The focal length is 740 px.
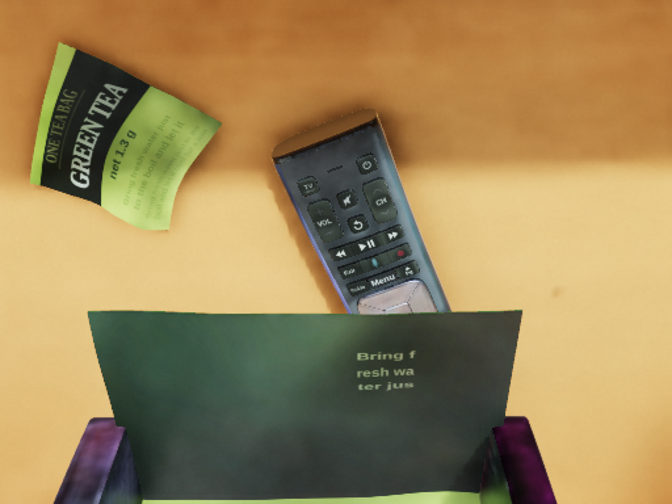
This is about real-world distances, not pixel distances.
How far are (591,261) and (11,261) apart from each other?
0.29 metres

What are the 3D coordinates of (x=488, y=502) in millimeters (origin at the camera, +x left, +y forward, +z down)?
(-27, 133, 45)

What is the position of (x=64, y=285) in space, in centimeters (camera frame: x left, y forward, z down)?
(13.6, 37.1, 1.7)

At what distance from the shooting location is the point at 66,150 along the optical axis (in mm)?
332

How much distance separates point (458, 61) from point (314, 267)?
0.399ft

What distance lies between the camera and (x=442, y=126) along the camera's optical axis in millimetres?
339

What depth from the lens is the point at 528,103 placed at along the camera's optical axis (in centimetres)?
33.6

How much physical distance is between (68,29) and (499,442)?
265 mm

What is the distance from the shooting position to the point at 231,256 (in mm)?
367

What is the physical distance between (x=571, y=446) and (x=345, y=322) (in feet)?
1.21

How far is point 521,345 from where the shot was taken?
1.316 ft

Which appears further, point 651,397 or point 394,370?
point 651,397

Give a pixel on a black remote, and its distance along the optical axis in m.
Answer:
(378,230), 0.333 m

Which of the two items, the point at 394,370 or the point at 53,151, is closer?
the point at 394,370

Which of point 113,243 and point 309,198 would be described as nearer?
point 309,198

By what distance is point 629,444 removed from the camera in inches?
17.31

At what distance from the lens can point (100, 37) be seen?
31.4 cm

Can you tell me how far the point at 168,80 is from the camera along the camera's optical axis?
0.32 meters
